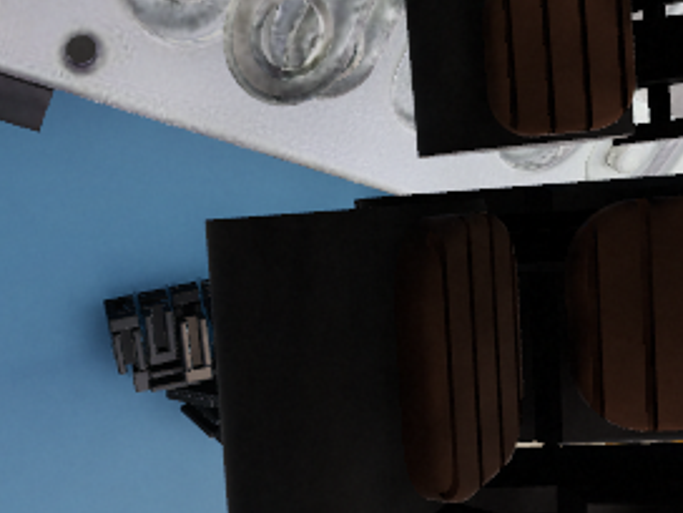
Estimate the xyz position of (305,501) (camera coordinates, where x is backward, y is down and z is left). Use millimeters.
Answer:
(-45, 13, 2)

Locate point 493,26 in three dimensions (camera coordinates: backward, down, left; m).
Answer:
(-0.090, -0.024, -0.016)

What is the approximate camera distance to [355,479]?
46mm

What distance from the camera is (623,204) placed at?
0.211ft

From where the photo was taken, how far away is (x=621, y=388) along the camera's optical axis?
6.5 centimetres

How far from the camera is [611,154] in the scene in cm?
17.7

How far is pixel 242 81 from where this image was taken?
3.78 inches

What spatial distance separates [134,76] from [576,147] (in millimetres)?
90

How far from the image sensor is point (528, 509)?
0.068 meters

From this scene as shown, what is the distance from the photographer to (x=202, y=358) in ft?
0.710

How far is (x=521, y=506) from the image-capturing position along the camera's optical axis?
68mm

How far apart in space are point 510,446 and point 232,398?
0.071 ft

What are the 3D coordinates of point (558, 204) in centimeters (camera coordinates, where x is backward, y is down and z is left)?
(-6.6, -0.4, -1.6)

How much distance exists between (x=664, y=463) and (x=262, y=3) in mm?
62

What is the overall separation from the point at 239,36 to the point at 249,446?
0.198ft

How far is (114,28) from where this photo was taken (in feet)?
0.396
